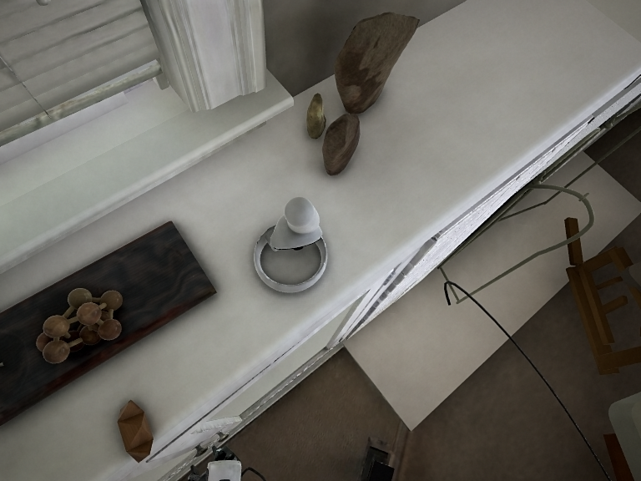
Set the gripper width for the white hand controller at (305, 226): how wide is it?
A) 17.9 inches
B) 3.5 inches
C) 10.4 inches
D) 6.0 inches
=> B) 3.5 inches
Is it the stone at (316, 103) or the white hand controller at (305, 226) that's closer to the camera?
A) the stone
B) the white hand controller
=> B) the white hand controller
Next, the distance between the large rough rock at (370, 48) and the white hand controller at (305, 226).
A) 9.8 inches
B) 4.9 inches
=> A) 9.8 inches
